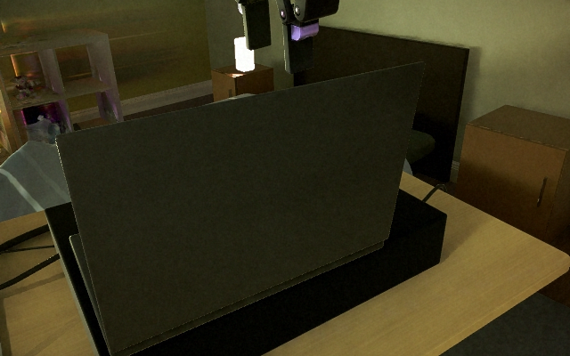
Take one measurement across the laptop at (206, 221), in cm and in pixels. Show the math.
Physical span ≈ 41.0 cm
Edge pixels: (72, 249), (399, 183)
Span in the image = sqrt((399 - 72)^2 + (249 - 183)^2) = 334 px
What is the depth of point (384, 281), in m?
0.647
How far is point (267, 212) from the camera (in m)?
0.452
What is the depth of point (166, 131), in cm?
35.1
